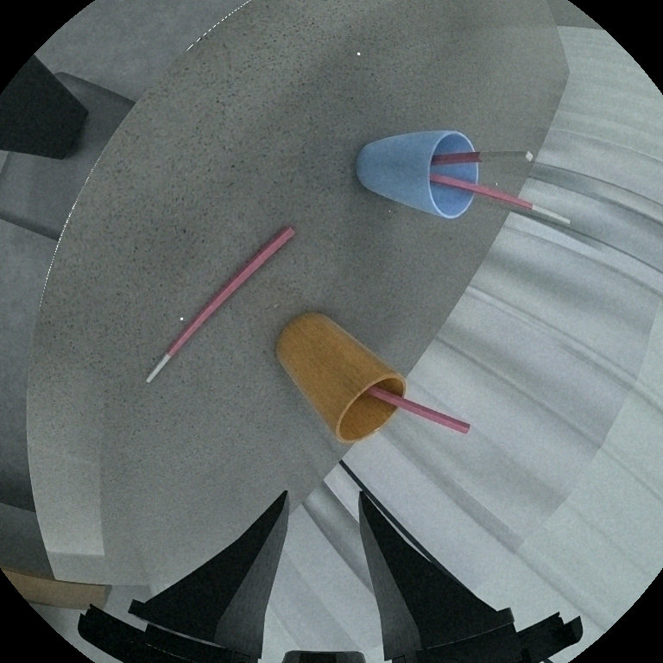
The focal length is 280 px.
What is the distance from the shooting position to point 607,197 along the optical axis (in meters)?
0.337

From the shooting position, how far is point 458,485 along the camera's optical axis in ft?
1.432

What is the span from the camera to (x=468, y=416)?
17.68 inches

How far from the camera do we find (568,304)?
0.384 meters

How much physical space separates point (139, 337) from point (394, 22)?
43.9 centimetres

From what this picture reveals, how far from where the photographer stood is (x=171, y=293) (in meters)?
0.221

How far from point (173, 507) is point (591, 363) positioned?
0.743m

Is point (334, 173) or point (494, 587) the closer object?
point (334, 173)

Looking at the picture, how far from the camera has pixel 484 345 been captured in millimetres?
487

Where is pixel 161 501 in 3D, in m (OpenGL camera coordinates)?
(-0.266, -0.266, -0.328)

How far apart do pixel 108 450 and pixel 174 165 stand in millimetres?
320

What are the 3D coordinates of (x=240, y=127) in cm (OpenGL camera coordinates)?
(-7.6, 17.0, -18.2)

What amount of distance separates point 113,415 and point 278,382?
20.7 centimetres

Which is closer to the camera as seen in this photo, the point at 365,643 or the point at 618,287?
the point at 618,287

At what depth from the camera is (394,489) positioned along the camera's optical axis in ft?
1.588

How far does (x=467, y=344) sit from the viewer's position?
510 millimetres

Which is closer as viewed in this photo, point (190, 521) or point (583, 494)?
point (583, 494)
